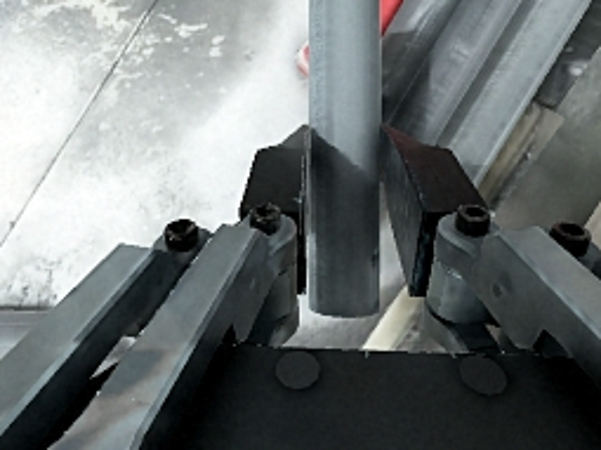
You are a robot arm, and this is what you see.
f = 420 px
1. If you measured from the camera, how much farther would the surface at 564,31 be than the surface at 434,328? Use a full sentence.
The offset in depth of the surface at 564,31 relative to the surface at 434,328 is 8.8 cm.
2. Please compare the surface at 404,140 and the surface at 474,90 and say which is nearer to the camera. Use a full sentence.
Between the surface at 404,140 and the surface at 474,90, the lens is nearest to the surface at 404,140.
3. Straight-line distance, the surface at 404,140 to the surface at 366,194? Use a full sentence.
Going straight from the surface at 404,140 to the surface at 366,194 covers 2.1 cm.
